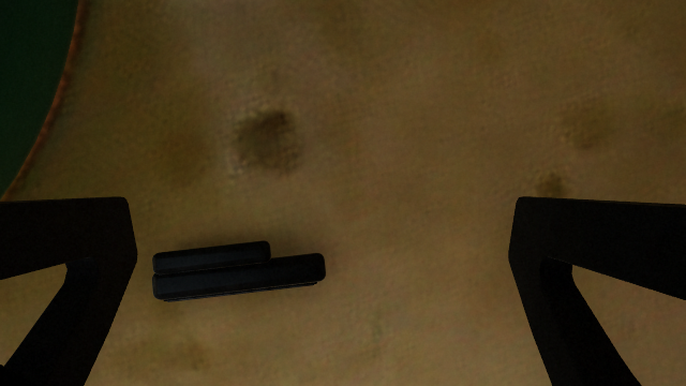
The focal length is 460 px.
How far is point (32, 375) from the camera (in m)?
0.069
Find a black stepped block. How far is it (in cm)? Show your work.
Pixel: (265, 276)
Edges: (152, 278), (324, 258)
Apparent size = sqrt((324 - 152)^2 + (278 - 258)^2) = 173 px
True size ≈ 4.7 cm
Depth = focal length * true size / apparent size = 460 * 4.7 / 173 = 12.5 cm
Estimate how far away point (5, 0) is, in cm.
10.2
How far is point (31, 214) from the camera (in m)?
0.065
